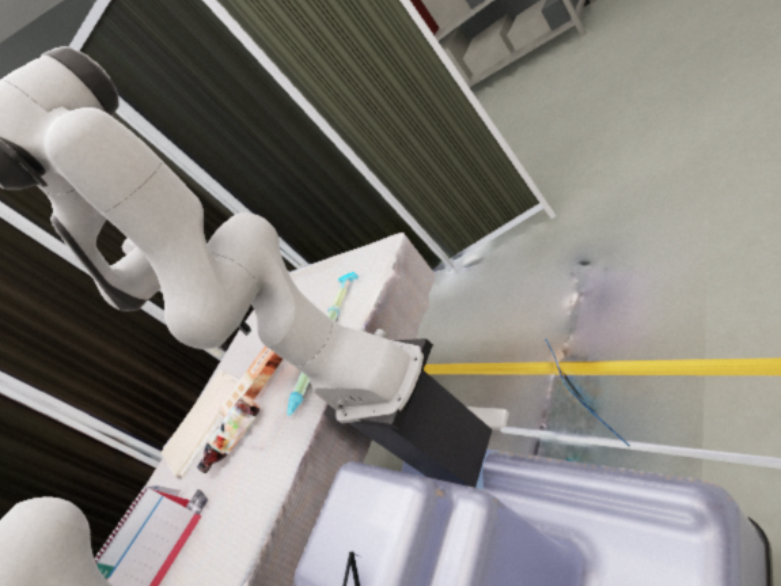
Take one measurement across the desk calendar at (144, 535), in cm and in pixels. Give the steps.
Physical size ≈ 14.0 cm
Opposite edges: (121, 521), (176, 556)
Size in pixels = √((176 - 121)² + (556 - 521)²) = 65 px
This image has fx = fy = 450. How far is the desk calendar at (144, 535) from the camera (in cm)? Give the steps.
Depth = focal length · physical size / size in pixels = 450 · 14.0 / 65 = 96.9 cm
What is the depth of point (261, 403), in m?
1.149
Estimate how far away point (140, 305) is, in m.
0.937
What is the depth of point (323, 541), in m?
0.672
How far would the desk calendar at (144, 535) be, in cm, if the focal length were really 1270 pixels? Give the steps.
Depth = focal length · physical size / size in pixels = 1270 · 14.0 / 65 = 273.5 cm
